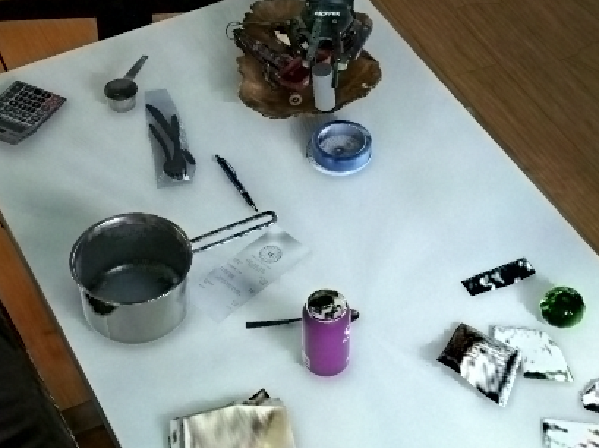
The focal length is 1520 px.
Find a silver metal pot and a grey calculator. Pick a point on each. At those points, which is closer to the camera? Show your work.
Silver metal pot: pixel (119, 287), depth ≈ 222.4 cm
Grey calculator: pixel (16, 107), depth ≈ 248.5 cm
Compare the depths: 222.4 < 248.5
Closer: silver metal pot
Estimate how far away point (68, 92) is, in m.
2.532
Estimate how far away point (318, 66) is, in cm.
232.4
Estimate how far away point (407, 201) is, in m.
2.343
